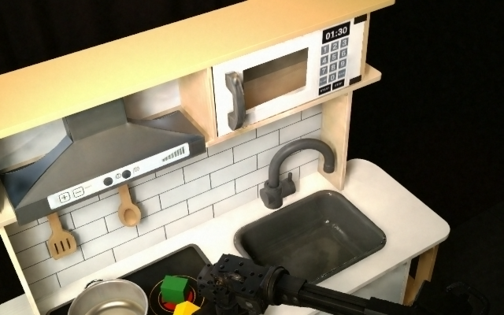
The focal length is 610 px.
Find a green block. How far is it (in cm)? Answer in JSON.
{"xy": [172, 293], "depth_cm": 97.3}
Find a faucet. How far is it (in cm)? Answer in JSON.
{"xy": [274, 195], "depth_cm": 113.5}
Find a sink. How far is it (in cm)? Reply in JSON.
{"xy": [299, 229], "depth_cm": 118.1}
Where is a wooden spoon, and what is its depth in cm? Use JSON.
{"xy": [129, 210], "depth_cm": 99.3}
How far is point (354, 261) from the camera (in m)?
1.044
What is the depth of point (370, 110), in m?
2.344
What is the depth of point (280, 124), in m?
1.104
